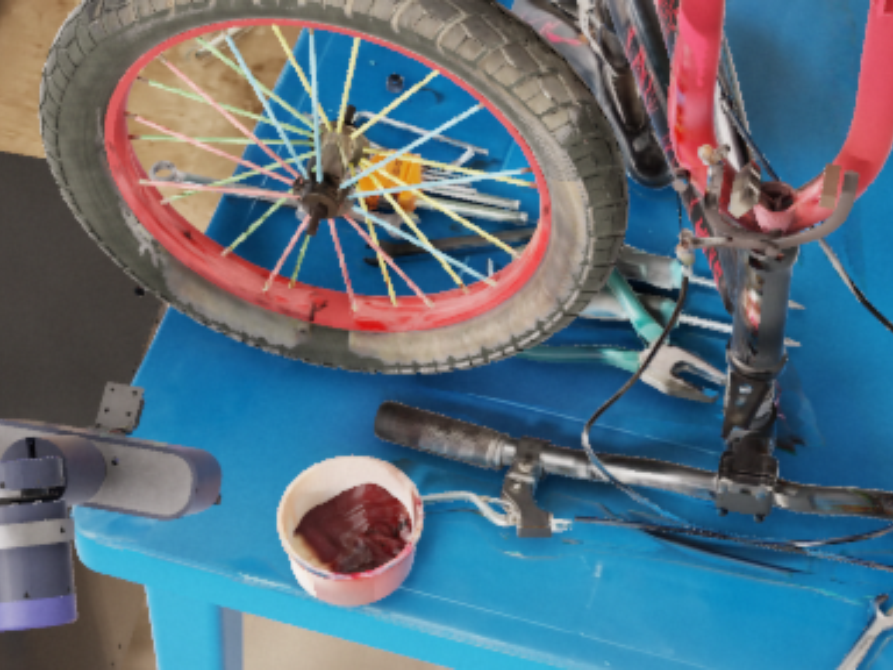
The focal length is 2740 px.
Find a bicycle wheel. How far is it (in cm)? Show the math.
Pixel: (536, 310)
Endpoints: (58, 187), (627, 187)
Span in the image = 627 − 58 = 569 px
Actual span ≈ 43.1 cm
Depth = focal length × actual span / span in the image = 2740 × 43.1 / 569 = 207.5 cm
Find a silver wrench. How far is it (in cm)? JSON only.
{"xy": [875, 619], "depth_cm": 201.4}
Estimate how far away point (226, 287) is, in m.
2.114
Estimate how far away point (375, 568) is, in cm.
201.9
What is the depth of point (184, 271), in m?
2.104
